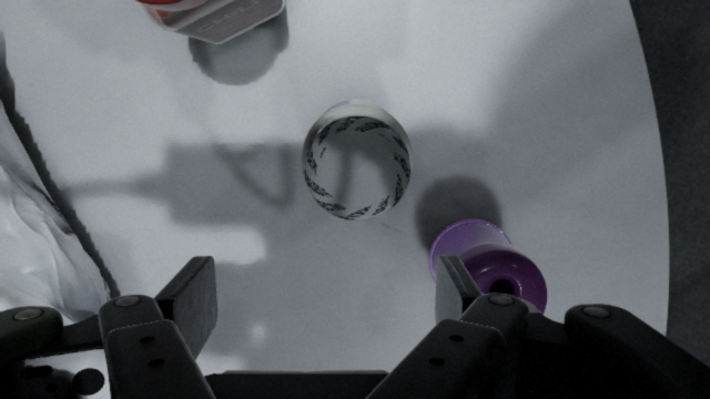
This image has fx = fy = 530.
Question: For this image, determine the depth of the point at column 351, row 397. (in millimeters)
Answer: ~84 mm

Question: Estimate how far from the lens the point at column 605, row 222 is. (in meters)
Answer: ~0.289 m

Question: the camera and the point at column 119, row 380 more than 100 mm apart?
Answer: Nope

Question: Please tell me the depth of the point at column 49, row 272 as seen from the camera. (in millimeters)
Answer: ~247 mm

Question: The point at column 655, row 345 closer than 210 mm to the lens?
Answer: Yep

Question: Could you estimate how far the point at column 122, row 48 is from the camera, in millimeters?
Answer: ~267 mm

